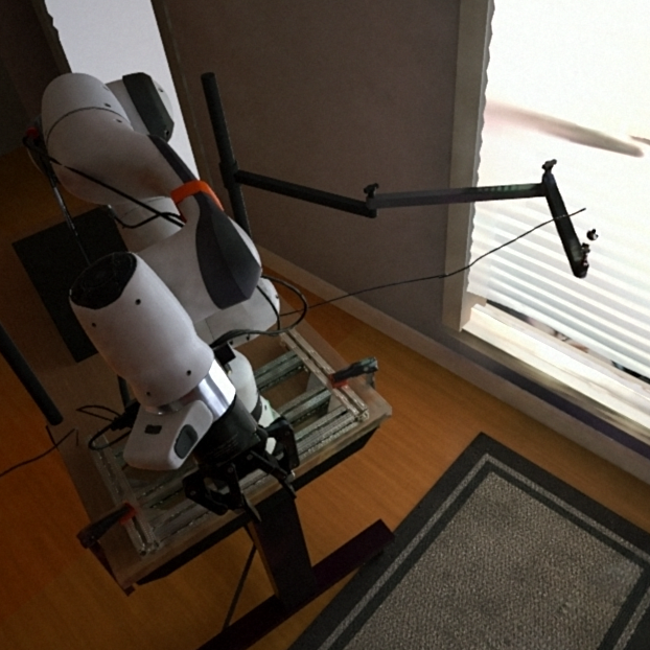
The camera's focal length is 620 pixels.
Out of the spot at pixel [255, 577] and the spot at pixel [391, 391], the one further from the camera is the spot at pixel [391, 391].
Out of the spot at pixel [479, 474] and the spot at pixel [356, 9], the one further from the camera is the spot at pixel [479, 474].
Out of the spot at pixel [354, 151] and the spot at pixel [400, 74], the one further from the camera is the spot at pixel [354, 151].
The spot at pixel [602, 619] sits 166 centimetres from the camera.
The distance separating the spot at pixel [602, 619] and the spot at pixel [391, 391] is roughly 96 centimetres.
